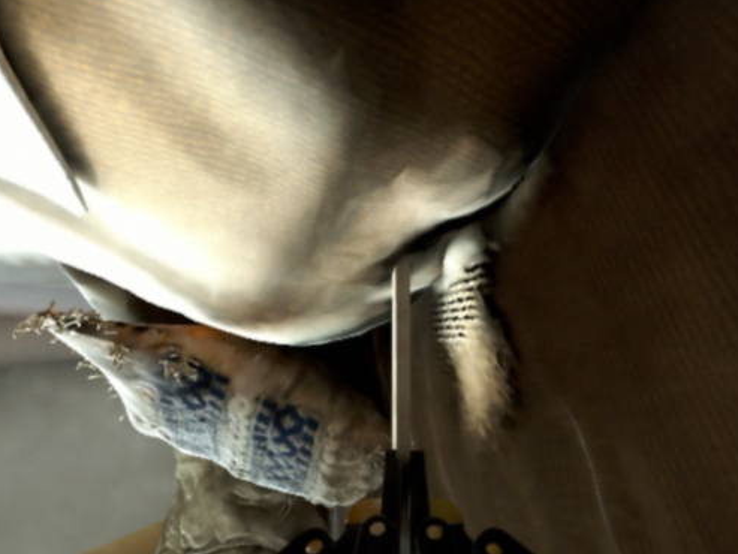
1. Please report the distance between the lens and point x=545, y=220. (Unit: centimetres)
about 17.8 centimeters
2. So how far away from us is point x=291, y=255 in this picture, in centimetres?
about 20.8 centimeters
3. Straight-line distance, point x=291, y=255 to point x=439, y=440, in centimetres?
about 21.6 centimeters
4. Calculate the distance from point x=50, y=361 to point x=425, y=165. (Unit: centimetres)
about 164.3 centimeters
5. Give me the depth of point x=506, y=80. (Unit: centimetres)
about 12.7 centimeters
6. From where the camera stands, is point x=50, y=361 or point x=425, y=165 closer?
point x=425, y=165
